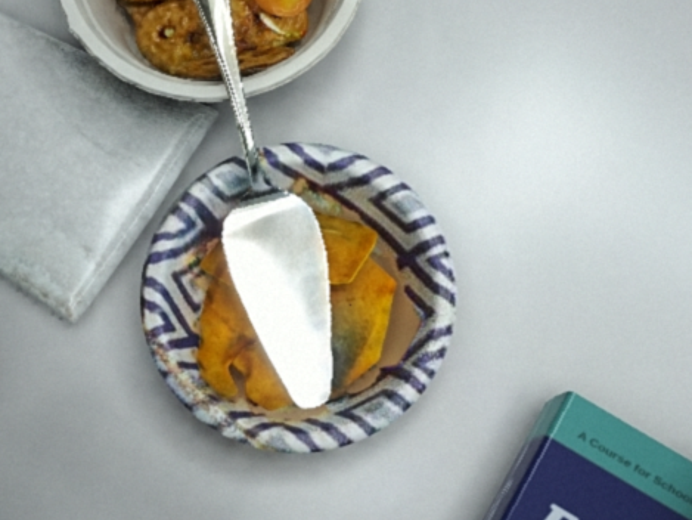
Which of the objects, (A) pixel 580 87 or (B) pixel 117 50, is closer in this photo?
(B) pixel 117 50

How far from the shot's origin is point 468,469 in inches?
21.47

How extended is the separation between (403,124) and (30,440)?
0.817 feet

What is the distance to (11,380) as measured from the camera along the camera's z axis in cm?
54.9

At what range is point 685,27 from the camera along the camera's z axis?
1.983 ft

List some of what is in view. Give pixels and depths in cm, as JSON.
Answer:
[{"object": "white rectangular sheet", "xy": [83, 183], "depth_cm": 56.0}, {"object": "silver cake server", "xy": [260, 257], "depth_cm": 53.5}]

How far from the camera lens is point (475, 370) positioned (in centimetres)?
55.7

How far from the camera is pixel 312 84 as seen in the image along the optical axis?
0.590 m

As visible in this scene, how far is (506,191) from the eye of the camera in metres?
0.579

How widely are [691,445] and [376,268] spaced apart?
0.593 feet

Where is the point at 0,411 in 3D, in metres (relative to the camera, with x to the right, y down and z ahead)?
(-0.170, 0.074, 0.545)

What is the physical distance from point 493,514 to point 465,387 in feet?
0.220

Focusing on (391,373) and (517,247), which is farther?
(517,247)

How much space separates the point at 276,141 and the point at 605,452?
23.0cm

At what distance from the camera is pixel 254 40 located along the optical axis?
1.872 feet

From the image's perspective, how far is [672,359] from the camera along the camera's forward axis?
0.561m

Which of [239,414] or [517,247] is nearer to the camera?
[239,414]

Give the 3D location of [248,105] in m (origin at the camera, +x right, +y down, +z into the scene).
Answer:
(-0.052, -0.082, 0.586)
